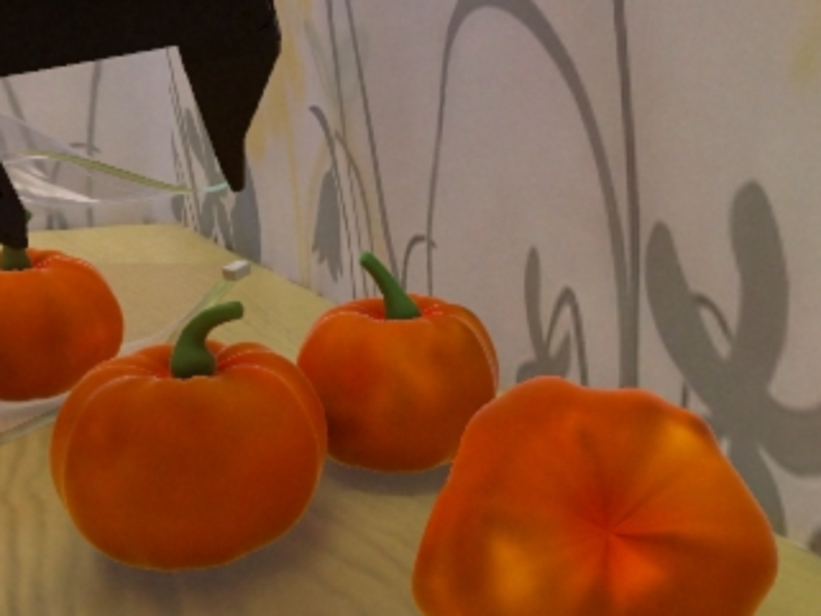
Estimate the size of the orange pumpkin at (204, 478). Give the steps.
Actual span ≈ 7.6 cm
Edge pixels: (137, 350), (245, 555)
Span in pixels = √((245 - 137)² + (555 - 350)²) = 232 px
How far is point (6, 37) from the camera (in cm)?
16.2
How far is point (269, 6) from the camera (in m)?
0.176
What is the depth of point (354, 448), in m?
0.325
